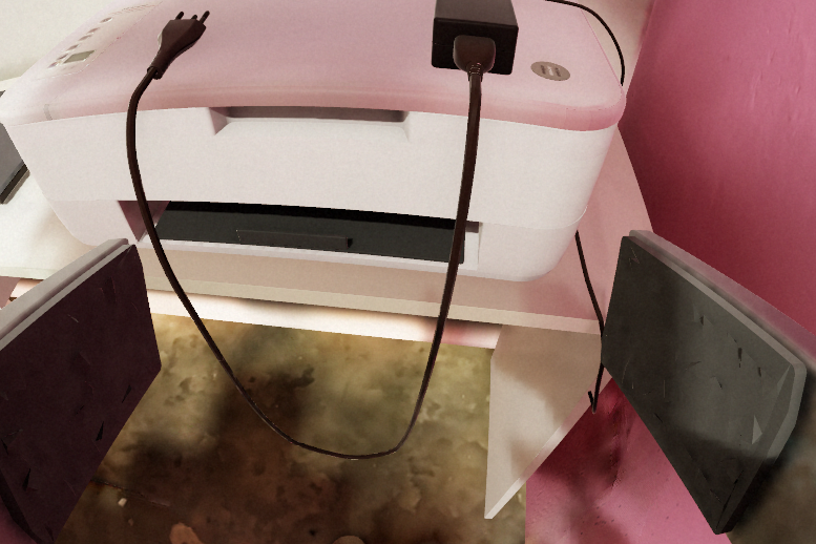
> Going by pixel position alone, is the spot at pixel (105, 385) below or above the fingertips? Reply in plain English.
In the photo, the spot at pixel (105, 385) is below the fingertips.
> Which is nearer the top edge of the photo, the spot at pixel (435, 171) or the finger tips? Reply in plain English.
The spot at pixel (435, 171) is closer to the top edge than the finger tips.
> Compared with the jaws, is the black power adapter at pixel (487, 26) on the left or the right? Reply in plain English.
From what I can see, right.
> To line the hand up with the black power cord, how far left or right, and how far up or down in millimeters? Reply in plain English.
40 mm right and 24 mm up, then it's aligned.
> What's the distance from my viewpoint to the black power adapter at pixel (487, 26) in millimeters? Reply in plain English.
Its depth is about 217 mm.
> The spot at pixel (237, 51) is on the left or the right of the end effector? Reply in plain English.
Left, that's it.
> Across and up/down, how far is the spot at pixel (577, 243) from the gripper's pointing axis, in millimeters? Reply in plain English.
Aligning the claw with the spot at pixel (577, 243) in gripper coordinates takes 155 mm right and 73 mm down.
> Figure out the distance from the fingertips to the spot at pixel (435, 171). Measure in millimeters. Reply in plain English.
About 207 mm from the spot at pixel (435, 171).
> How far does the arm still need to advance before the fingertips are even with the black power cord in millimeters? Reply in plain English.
145 mm.
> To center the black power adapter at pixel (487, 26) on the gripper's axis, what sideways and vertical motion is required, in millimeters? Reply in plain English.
The sideways and vertical offset from the gripper's axis to the black power adapter at pixel (487, 26) is 55 mm right and 70 mm up.
